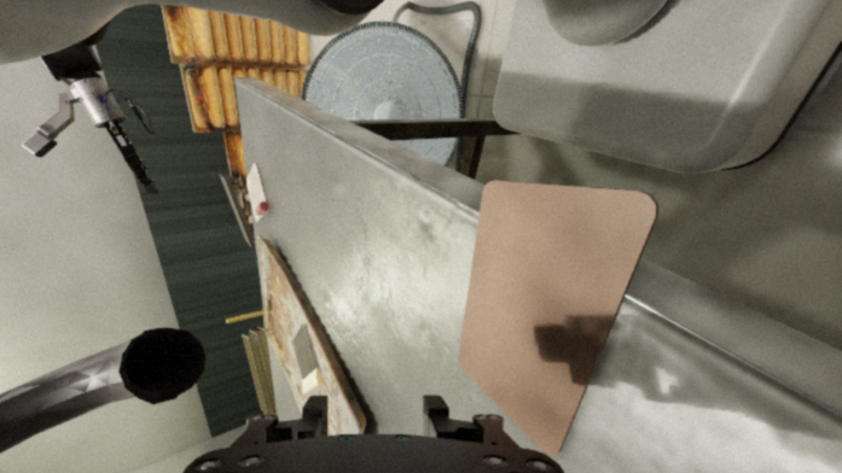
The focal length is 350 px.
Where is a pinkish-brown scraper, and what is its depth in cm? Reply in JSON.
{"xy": [521, 286], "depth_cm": 19.3}
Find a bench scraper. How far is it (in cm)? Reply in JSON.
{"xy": [301, 342], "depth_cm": 67.0}
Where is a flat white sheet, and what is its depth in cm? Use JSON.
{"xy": [254, 173], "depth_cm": 70.6}
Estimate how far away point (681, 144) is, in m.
0.538
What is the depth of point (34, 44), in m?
0.238
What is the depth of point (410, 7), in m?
1.331
